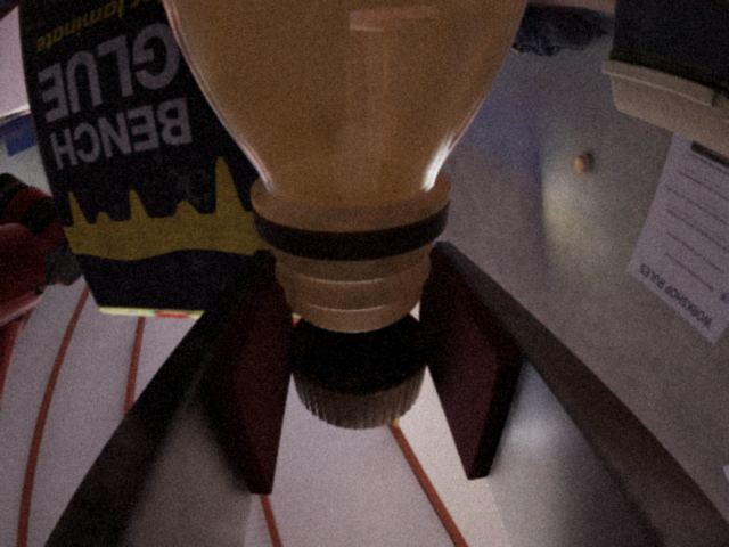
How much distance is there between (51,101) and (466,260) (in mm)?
184

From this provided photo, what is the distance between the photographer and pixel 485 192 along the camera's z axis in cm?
82.3

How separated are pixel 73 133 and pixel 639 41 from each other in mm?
478

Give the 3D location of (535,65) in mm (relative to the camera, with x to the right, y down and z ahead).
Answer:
(339, -412, 554)

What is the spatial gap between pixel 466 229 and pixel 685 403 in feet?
2.29

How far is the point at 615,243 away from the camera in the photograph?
1.653 feet

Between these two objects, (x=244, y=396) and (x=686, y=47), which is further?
(x=686, y=47)

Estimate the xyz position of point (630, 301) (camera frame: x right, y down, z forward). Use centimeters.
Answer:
(46.5, 4.9, 49.2)

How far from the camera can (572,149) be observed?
545mm

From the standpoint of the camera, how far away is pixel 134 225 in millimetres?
140

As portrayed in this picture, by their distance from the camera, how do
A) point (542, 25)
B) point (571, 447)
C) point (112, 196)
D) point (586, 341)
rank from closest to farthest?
point (571, 447)
point (112, 196)
point (542, 25)
point (586, 341)

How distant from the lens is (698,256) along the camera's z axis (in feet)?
1.15

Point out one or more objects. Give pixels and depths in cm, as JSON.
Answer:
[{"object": "dark cord-wrapped cylinder", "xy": [573, 31], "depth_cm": 38.3}]

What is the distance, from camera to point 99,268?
6.05 inches

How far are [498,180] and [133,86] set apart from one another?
792 mm

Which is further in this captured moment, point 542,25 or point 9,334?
point 542,25

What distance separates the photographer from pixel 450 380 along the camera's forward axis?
5.5cm

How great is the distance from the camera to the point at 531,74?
0.57 meters
